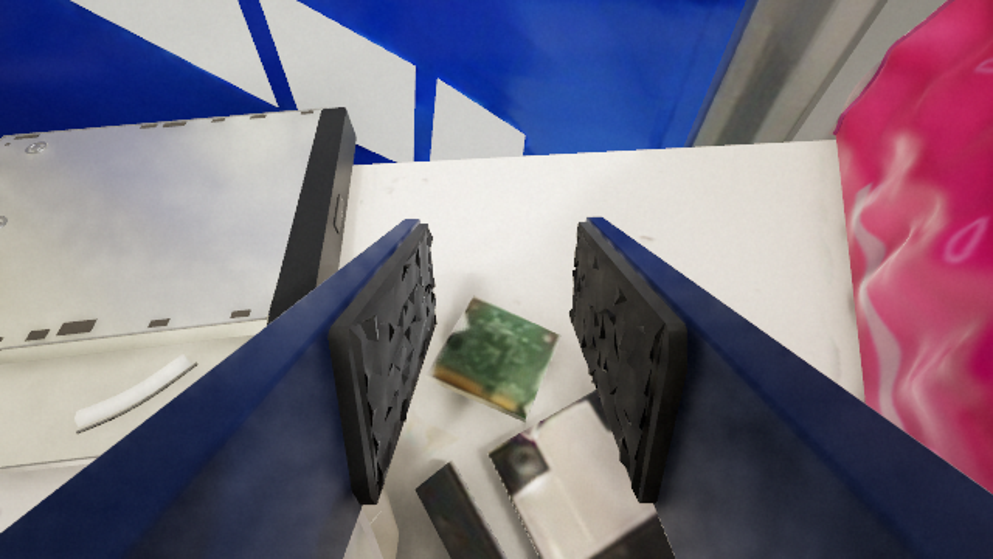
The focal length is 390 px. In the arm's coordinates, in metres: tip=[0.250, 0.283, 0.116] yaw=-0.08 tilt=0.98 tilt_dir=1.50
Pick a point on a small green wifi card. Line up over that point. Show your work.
Small green wifi card: at (483, 336)
Where the gripper would land: (504, 322)
Offset right in the image ≈ -0.006 m
Offset up in the image ≈ -0.004 m
Image right, in the arm's axes = (cos(yaw), sin(yaw)) = (cos(-0.08), sin(-0.08)) = (0.997, -0.080)
Image up, in the arm's axes = (-sin(yaw), cos(yaw)) = (0.080, 0.997)
Move = offset right * image right + offset up * image up = -0.006 * (0.997, -0.080) + (-0.004) * (0.080, 0.997) = (-0.006, -0.004) m
Goal = tip + move = (0.250, 0.283) + (-0.006, -0.004) = (0.244, 0.279) m
Length of the move = sqrt((-0.006)^2 + (-0.004)^2) = 0.007 m
Lined up before the move (within 0.02 m)? 0.007 < 0.02, so yes
